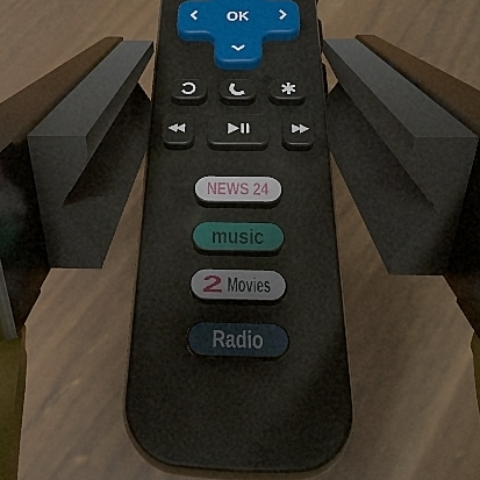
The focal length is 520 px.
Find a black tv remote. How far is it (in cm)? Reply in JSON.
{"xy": [229, 19], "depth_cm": 12.3}
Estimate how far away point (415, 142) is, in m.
0.062
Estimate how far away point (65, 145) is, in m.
0.065
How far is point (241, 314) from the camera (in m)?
0.094
